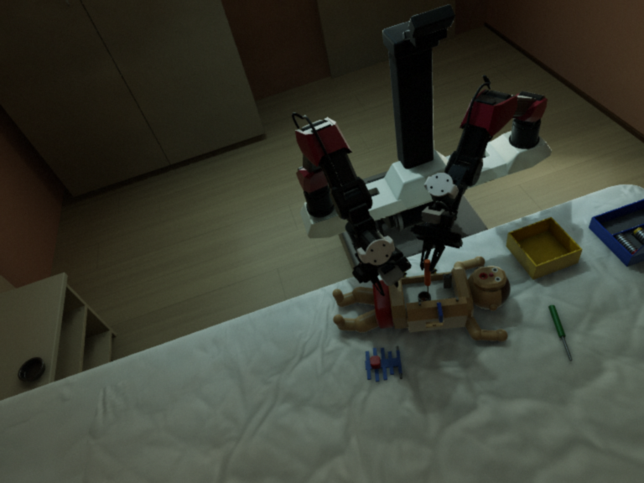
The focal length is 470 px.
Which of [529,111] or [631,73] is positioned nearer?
[529,111]

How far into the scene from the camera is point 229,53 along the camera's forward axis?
97.52 inches

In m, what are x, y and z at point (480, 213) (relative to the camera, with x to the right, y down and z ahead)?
(0.727, -0.129, 2.183)

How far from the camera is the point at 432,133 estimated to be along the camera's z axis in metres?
1.431

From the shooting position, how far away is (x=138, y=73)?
2.422 m

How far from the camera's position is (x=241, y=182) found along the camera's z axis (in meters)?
2.669

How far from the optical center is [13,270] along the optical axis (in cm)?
217.0

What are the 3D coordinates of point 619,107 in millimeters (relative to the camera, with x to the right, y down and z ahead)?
(1486, -669, 2371)

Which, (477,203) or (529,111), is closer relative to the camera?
(529,111)

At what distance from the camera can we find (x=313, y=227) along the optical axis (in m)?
1.465

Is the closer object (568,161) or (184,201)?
(568,161)

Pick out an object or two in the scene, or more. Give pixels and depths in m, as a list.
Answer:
- dark oval disc (34, 366): 1.532 m
- ribs (377, 361): 1.133 m
- manikin (407, 311): 1.038 m

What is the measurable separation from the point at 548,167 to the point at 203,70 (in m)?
1.818

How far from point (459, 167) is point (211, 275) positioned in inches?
56.93

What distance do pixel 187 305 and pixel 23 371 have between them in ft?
2.400

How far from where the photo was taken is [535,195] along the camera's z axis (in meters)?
2.189

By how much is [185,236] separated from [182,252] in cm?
11.5

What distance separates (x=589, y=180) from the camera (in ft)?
7.173
